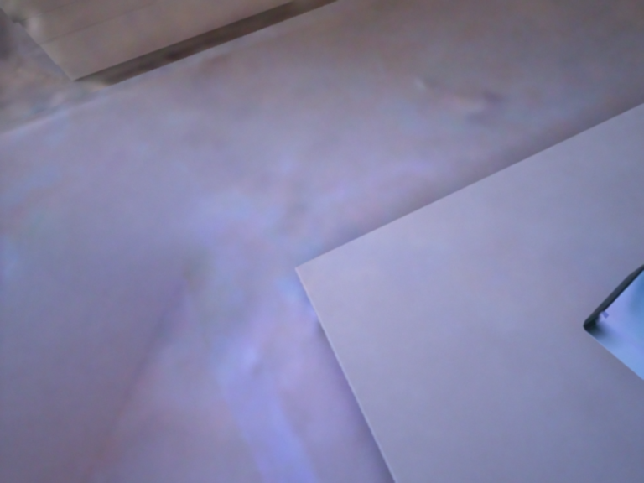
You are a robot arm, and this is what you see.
Checking point [437, 468] against point [620, 161], the one with less depth is point [437, 468].
Between point [638, 347] and point [559, 412], the one more in the foreground is point [638, 347].
Relative to the camera, point [596, 183] sits at a depth of 5.5 in.
